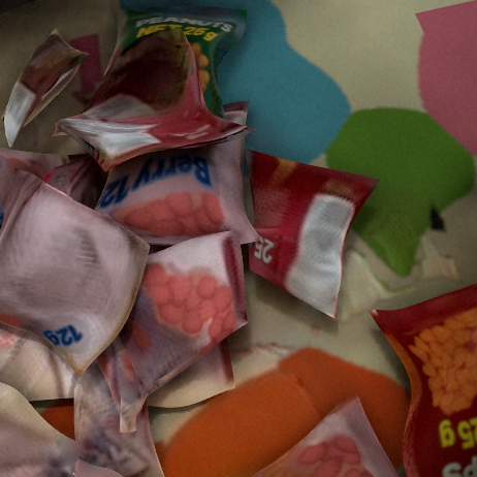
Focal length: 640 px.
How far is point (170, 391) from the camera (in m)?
0.342
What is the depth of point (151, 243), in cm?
35.9
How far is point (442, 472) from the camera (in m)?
0.300
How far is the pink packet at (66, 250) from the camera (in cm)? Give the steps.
True span ≈ 7.4 cm
Edges: (21, 330), (91, 208)
Span in pixels = √((91 − 21)² + (330 − 208)²) = 141 px
Distance from the camera = focal length × true span / span in pixels = 640 × 7.4 / 141 = 33.6 cm
